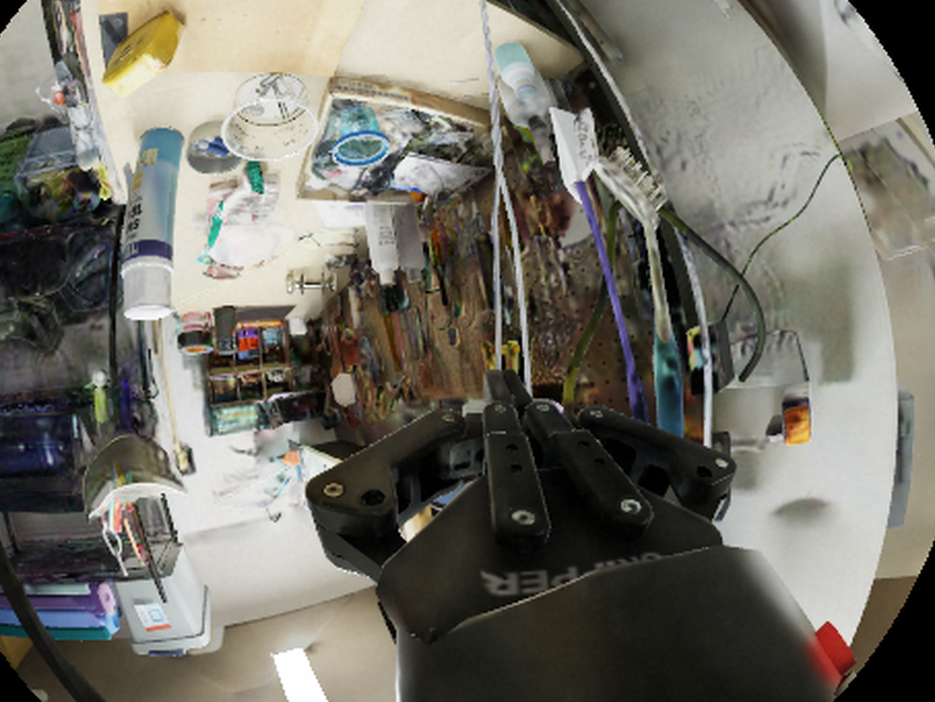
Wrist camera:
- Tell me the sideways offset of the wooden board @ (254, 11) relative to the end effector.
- Left: 19.6 centimetres
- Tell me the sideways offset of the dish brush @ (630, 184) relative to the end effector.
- Right: 12.0 centimetres
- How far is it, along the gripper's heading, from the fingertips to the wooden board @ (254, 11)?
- 14.9 centimetres
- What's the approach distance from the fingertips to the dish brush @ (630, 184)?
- 10.4 centimetres
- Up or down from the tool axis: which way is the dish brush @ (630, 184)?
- Up
